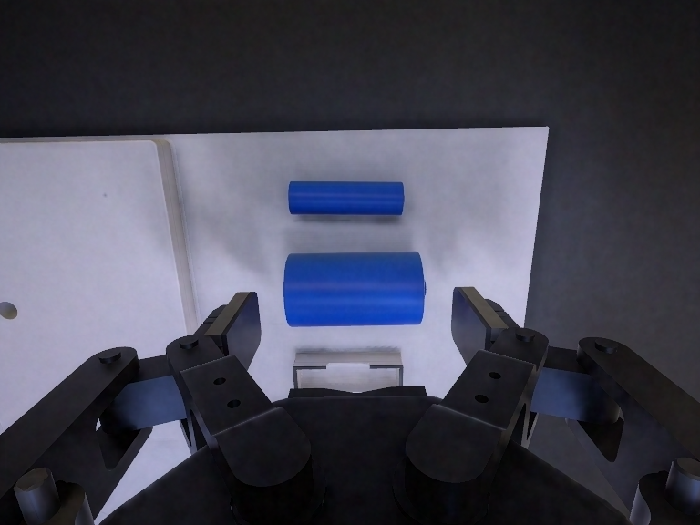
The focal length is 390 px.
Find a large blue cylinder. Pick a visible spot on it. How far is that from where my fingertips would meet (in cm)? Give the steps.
Where the fingertips would meet: at (355, 309), depth ~ 15.4 cm
Large blue cylinder: at (365, 302), depth ~ 15.7 cm
Ahead = object depth - fingertip depth = 15.7 - 15.4 = 0.3 cm
Right of the fingertips ~ 0.4 cm
Down from the fingertips ~ -0.3 cm
Straight-line distance = sqrt(ahead**2 + right**2 + down**2) = sqrt(0.3**2 + 0.4**2 + (-0.3)**2) = 0.6 cm
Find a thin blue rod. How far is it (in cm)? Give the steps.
Location: (392, 195)
Edge pixels: (288, 198), (404, 198)
Size in the image = 404 - 288 = 116 px
Physical size ~ 4.9 cm
Distance from the camera = focal length * physical size / size in the image = 390 * 4.9 / 116 = 16.5 cm
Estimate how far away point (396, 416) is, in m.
0.078
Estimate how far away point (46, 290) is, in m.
0.178
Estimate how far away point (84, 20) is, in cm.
16.3
